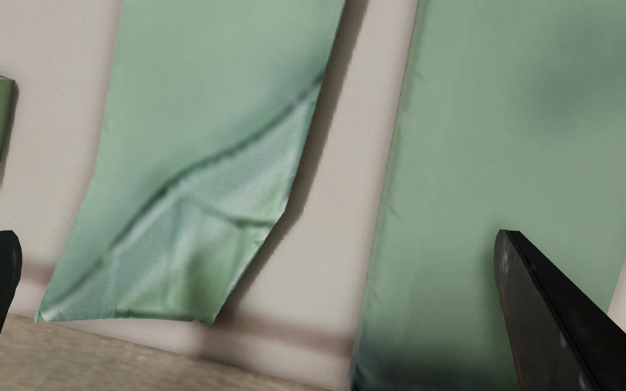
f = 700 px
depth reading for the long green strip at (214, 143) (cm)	15.4
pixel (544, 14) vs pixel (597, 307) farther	pixel (544, 14)
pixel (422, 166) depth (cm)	15.8
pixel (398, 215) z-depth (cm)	16.0
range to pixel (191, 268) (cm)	16.1
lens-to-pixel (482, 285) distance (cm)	16.1
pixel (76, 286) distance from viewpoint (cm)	15.9
